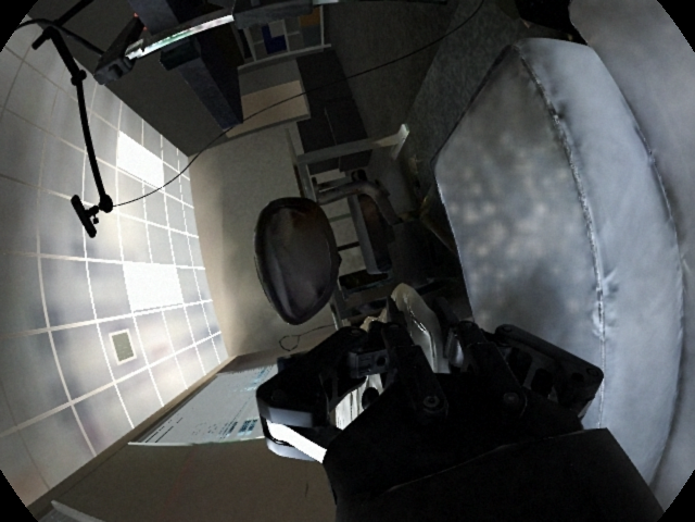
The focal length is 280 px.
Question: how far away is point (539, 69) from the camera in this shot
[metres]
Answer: 0.129 m

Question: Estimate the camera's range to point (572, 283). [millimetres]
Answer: 155 mm

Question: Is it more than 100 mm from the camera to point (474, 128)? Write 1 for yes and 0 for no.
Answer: 1

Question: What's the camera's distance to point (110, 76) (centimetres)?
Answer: 11.3 cm

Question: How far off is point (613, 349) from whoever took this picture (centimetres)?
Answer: 12.7 cm

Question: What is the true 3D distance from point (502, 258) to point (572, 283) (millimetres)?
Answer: 93 mm

